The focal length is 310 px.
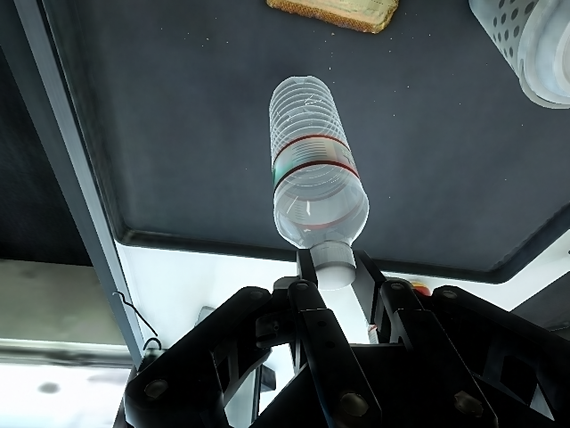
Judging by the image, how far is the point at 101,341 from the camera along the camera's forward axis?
150.1 cm

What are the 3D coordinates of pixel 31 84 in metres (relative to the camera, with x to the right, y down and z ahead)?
(-0.384, -0.196, 0.464)

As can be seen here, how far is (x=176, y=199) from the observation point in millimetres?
404

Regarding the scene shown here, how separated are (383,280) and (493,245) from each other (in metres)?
0.449

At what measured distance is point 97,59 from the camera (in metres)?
0.281

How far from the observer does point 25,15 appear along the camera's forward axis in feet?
1.234

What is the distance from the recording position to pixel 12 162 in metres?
1.252

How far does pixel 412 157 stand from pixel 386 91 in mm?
93

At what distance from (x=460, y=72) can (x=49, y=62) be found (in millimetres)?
507

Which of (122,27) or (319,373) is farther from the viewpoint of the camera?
(122,27)

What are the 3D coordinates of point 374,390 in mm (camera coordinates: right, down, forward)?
(23, 45, 78)

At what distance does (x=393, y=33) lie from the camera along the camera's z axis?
0.880ft

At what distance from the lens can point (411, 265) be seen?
501mm

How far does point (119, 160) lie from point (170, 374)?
1.120 feet

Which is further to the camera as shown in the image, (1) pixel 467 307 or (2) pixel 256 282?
(2) pixel 256 282

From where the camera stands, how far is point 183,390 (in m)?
0.075

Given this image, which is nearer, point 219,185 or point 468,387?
point 468,387

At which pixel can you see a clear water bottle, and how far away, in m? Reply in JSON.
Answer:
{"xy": [318, 156], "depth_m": 0.186}
